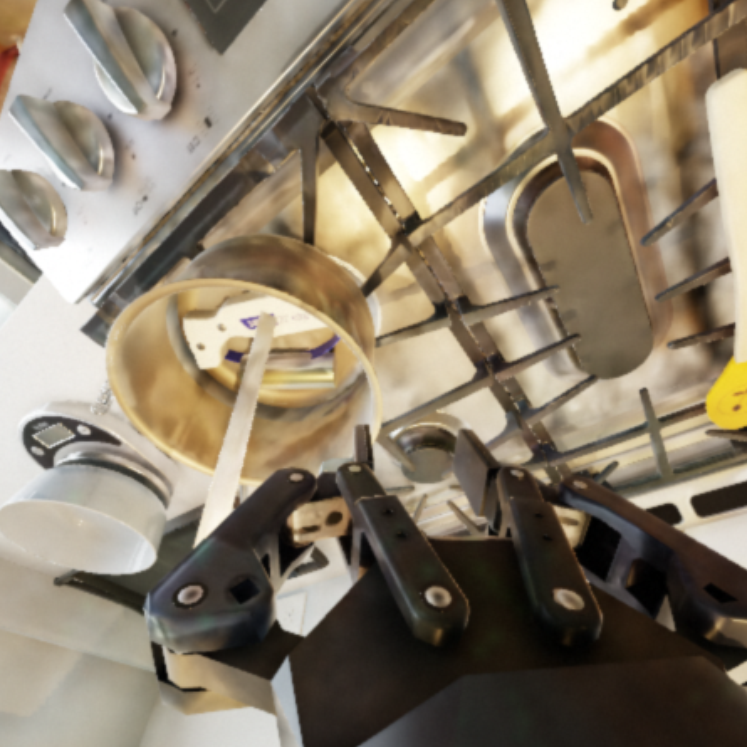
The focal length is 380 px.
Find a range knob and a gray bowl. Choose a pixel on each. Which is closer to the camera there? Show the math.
Range knob: pixel (5, 197), depth ≈ 26.9 cm
Gray bowl: pixel (84, 517), depth ≈ 54.0 cm
Compare the depths: 26.9 < 54.0
Answer: range knob
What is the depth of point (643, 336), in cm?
36.8
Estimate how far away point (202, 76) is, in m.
0.23
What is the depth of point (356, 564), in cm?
10.5
